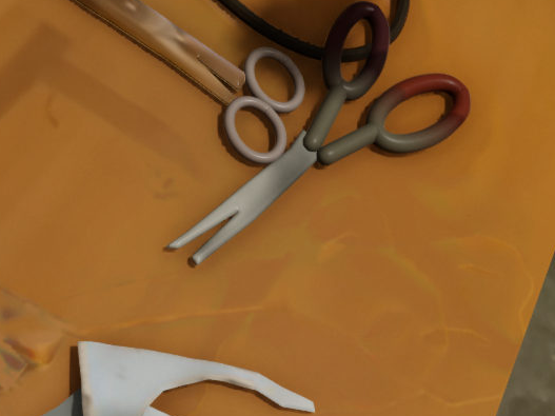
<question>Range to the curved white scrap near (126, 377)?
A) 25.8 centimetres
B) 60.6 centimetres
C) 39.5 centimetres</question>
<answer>C</answer>
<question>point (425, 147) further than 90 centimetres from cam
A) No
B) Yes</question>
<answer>A</answer>
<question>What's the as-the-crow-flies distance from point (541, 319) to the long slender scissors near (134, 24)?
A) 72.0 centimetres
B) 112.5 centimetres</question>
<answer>B</answer>
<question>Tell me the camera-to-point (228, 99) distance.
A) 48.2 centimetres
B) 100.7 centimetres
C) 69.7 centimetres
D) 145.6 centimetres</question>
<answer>A</answer>
